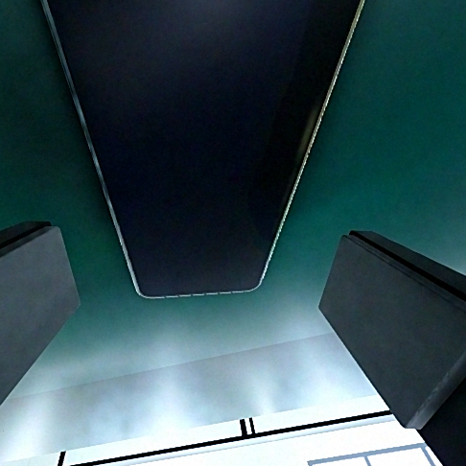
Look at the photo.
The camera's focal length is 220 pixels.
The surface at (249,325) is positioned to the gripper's right.
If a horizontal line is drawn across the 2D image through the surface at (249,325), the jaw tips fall above it.
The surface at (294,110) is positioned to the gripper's right.
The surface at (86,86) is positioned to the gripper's left.
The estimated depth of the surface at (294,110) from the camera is 7.1 cm.
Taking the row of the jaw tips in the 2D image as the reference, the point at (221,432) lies below it.
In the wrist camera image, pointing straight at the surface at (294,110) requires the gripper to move up.
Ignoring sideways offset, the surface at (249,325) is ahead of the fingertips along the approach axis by 9.6 cm.
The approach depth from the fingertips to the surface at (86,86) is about 1.7 cm.
